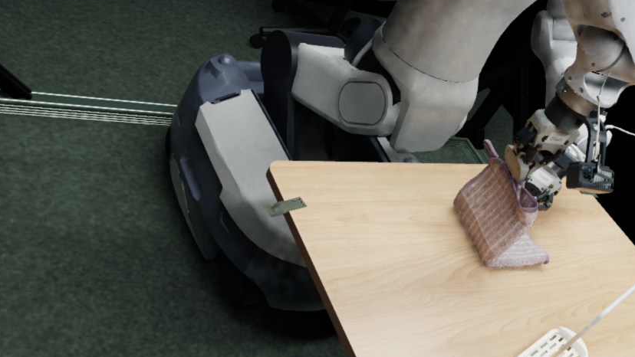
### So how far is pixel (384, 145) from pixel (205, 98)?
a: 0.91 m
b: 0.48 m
b

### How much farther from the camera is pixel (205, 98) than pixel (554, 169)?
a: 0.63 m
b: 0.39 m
b

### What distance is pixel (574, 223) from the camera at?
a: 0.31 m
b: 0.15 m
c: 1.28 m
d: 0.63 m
c

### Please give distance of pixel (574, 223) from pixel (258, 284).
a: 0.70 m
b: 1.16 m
a

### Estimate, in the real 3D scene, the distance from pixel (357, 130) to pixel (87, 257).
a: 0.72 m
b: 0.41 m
a

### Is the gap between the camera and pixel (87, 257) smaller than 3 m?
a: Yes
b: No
a

